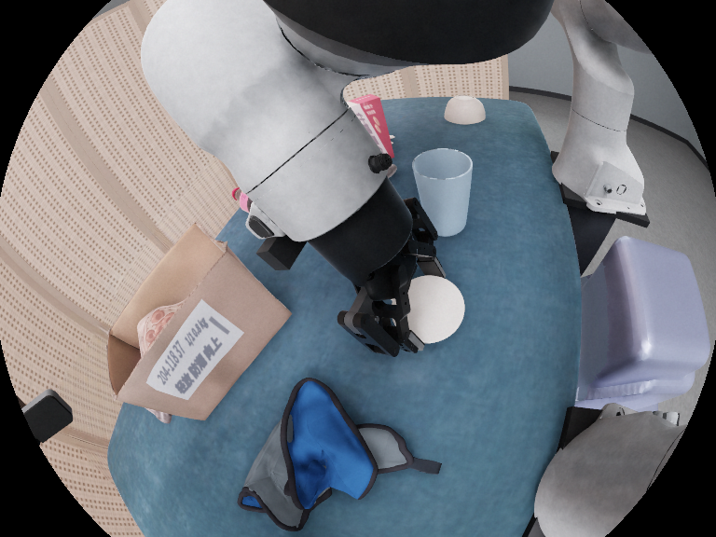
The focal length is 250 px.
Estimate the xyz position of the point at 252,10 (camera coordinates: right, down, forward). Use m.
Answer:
(-0.055, -0.134, 0.072)

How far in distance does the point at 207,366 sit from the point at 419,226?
11.89 inches

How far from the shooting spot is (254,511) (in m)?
0.18

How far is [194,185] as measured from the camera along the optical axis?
93.4cm

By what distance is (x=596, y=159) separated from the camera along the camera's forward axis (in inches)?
9.58

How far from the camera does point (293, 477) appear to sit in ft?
0.60

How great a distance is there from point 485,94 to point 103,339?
2.08 meters

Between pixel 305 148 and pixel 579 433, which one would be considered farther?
pixel 579 433

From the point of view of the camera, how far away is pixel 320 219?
0.14 m

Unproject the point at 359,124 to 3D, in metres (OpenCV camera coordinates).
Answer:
(0.001, -0.084, 0.131)

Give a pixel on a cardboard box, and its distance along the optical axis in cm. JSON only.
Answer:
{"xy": [195, 265], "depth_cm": 33.4}

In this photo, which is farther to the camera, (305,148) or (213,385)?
(213,385)

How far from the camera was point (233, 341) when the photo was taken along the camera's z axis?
282 mm

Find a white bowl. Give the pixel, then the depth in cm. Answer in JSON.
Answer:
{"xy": [466, 113], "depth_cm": 52.5}

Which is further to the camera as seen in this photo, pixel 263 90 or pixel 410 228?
pixel 410 228

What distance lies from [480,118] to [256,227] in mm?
651

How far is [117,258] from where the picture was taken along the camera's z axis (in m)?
0.68

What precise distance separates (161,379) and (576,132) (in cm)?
68.8

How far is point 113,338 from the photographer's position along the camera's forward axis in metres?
0.24

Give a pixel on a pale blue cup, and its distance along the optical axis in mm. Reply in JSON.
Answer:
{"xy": [437, 185], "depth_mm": 276}
